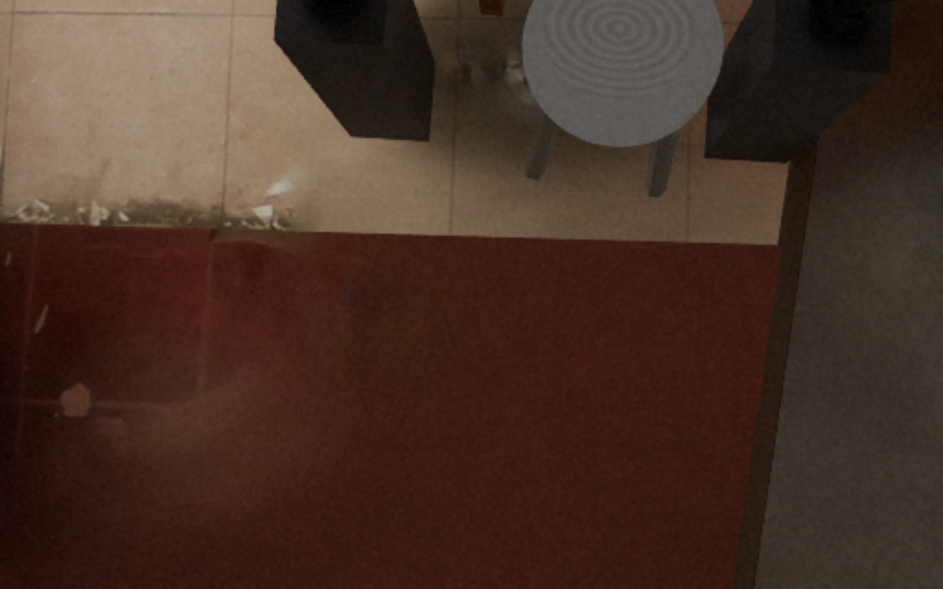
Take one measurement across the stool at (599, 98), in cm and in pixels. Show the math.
True span ~ 22.6 cm
Endpoints: (536, 98), (706, 98)
Span in pixels = 706 - 536 = 170 px
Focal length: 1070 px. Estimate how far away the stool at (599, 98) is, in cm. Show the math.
Depth = focal length * true span / span in pixels = 1070 * 22.6 / 170 = 142.2 cm
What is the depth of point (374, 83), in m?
1.52
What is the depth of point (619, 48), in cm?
142.6
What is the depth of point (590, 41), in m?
1.43
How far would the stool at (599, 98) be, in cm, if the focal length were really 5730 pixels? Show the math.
Depth = focal length * true span / span in pixels = 5730 * 22.6 / 170 = 761.8 cm
